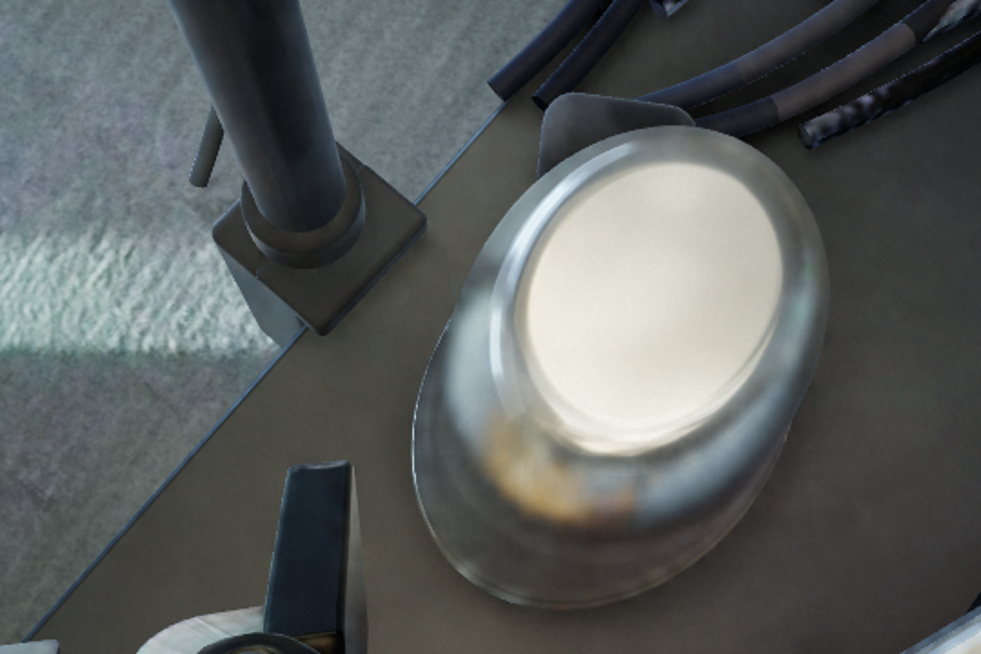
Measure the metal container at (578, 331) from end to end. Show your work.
Physical size ≈ 9.9 cm
Edge pixels: (511, 603), (732, 136)
Size in the image = √((732 - 511)² + (603 - 136)²) = 517 px
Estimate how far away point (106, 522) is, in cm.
105.3
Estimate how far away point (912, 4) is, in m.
0.314
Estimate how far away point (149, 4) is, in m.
1.183
